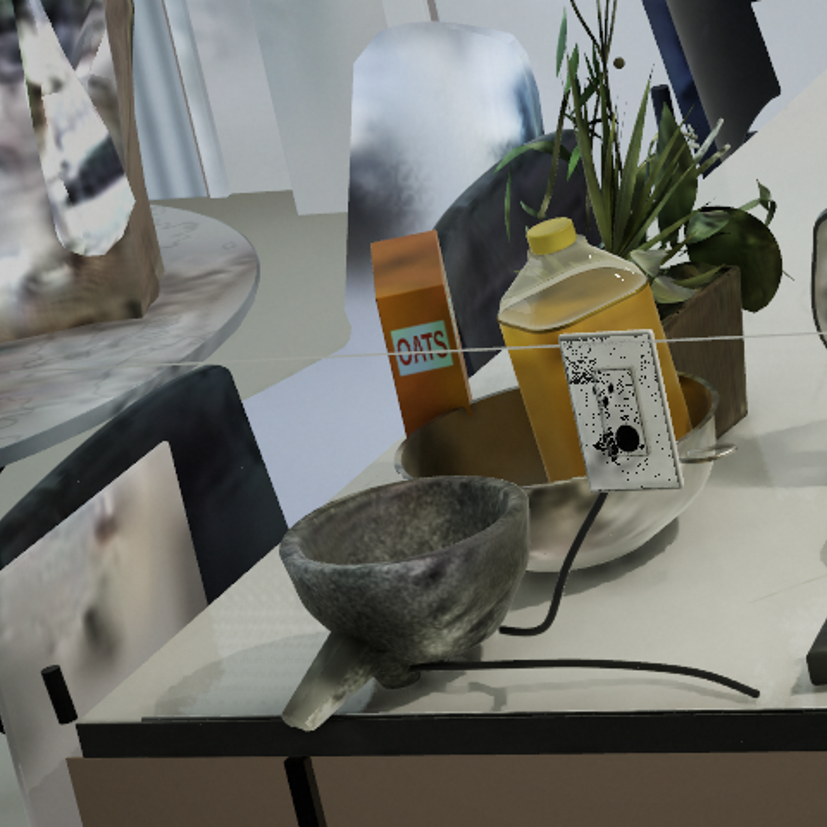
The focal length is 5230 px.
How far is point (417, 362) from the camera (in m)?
4.368
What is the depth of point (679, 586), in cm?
417.8
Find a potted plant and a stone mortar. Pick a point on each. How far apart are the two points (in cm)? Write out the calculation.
Potted plant: pixel (712, 283), depth ≈ 446.8 cm
Stone mortar: pixel (452, 560), depth ≈ 400.6 cm
Difference across the image ≈ 30.4 cm
Depth difference = 446.8 − 400.6 = 46.2 cm
Distance = √(difference across the image² + depth difference²) = √(30.4² + 46.2²) = 55.3 cm
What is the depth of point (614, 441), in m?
3.859
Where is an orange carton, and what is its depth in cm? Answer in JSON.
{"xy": [421, 316], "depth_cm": 435.5}
